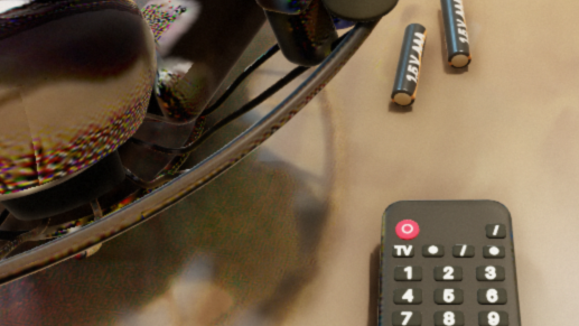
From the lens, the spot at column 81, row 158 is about 193 millimeters away.
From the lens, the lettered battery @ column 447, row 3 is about 342 millimeters away.
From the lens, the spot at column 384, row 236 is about 256 millimeters away.
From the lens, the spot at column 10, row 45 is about 185 millimeters away.
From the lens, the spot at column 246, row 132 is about 183 millimeters away.
